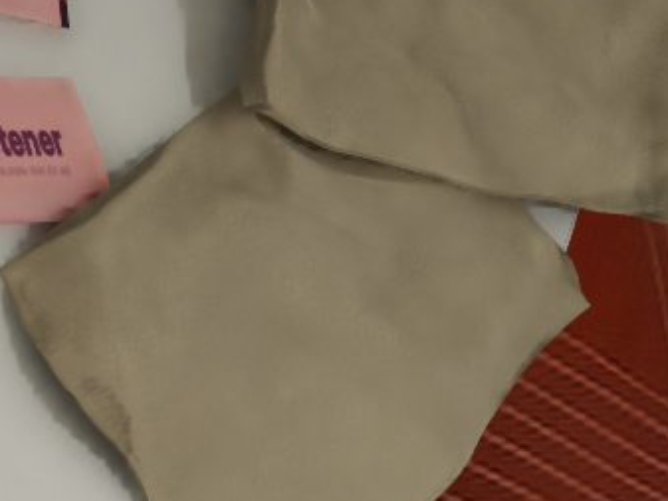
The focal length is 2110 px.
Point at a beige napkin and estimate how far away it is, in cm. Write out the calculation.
Location: (197, 333)
Edge pixels: (159, 146), (433, 500)
Span in pixels = sqrt((433 - 159)^2 + (500 - 146)^2) = 448 px
Real span ≈ 10.7 cm
Depth = focal length * real span / span in pixels = 2110 * 10.7 / 448 = 50.4 cm
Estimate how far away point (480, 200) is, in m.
0.551
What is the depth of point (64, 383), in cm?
45.6
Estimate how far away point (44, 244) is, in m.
0.464
